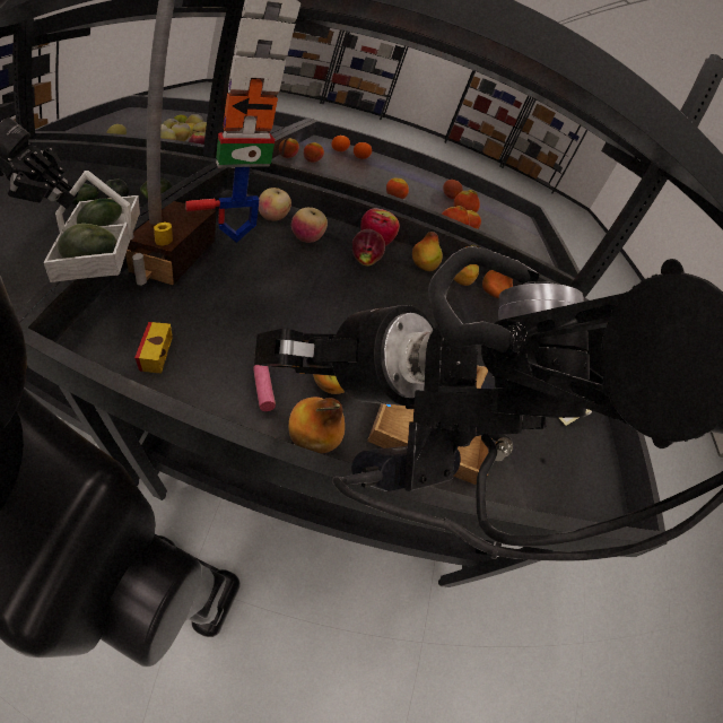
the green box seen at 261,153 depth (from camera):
418 millimetres
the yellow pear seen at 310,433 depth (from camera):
435 millimetres
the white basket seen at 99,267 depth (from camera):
391 millimetres
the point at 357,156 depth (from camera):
1319 millimetres
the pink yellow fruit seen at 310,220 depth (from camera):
742 millimetres
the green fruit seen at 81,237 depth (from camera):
360 millimetres
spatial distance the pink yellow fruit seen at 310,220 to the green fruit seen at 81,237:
486 millimetres
